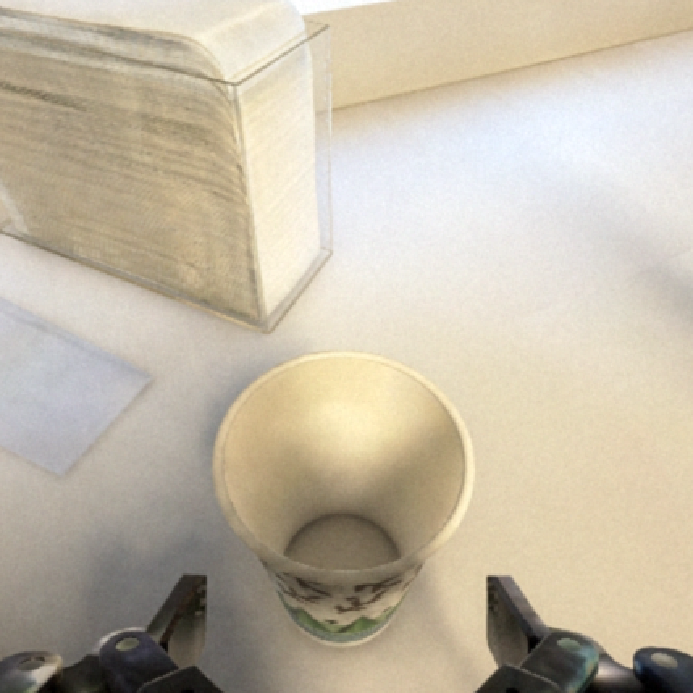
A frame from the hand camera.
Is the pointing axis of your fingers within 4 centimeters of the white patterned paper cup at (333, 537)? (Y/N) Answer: Y
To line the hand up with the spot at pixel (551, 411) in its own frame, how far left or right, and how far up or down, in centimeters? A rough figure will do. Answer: 12 centimeters right / 3 centimeters up
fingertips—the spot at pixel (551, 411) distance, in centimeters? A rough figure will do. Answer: around 20 centimeters
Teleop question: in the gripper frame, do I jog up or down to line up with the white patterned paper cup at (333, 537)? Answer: down
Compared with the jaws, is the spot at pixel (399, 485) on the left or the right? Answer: right
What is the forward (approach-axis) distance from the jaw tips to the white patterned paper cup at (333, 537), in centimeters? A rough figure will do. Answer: around 9 centimeters
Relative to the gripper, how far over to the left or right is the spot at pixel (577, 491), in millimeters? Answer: 125 millimeters right
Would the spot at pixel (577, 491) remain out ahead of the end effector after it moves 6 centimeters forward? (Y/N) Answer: Y
